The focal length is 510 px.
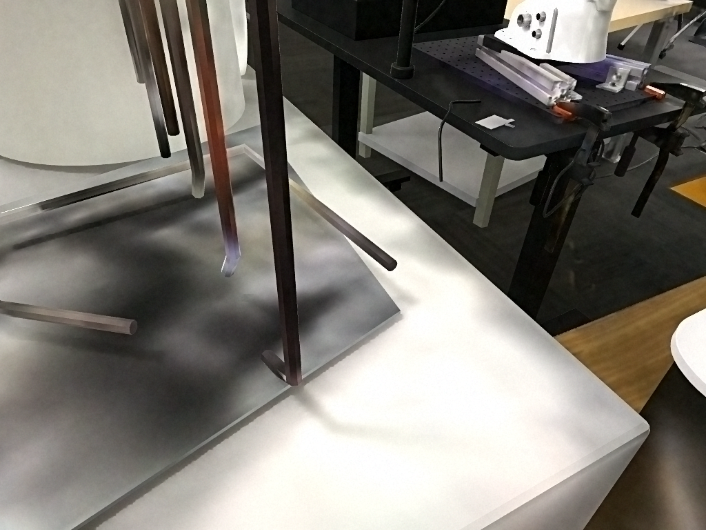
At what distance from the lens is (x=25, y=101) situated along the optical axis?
156 millimetres

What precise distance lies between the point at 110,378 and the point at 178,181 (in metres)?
0.08

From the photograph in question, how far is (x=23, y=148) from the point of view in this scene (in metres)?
0.17

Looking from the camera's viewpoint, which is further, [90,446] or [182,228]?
[182,228]

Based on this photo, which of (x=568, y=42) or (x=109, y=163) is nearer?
(x=109, y=163)

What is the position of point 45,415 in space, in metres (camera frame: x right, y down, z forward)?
(-0.057, 0.028, 0.095)

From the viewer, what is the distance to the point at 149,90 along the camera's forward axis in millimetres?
139

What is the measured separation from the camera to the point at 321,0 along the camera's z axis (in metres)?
1.30

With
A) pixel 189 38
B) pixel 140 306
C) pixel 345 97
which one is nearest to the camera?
pixel 140 306

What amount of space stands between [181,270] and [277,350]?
37mm

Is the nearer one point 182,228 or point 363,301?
point 363,301

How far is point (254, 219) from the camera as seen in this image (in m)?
0.15

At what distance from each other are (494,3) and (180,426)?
152.7 cm

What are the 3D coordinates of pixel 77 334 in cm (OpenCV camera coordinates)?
(-6.0, 1.5, 11.1)

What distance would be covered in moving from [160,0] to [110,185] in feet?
0.22

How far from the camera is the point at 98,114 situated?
160mm

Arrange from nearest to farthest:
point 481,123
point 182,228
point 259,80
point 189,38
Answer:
point 259,80, point 182,228, point 189,38, point 481,123

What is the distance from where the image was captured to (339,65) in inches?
67.40

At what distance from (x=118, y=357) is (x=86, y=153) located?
91mm

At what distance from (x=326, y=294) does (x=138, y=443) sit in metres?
0.05

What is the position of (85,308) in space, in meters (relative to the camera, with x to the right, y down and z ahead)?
(-0.062, 0.010, 0.118)

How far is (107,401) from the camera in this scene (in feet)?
0.32

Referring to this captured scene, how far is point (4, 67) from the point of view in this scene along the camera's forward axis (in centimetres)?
15.0
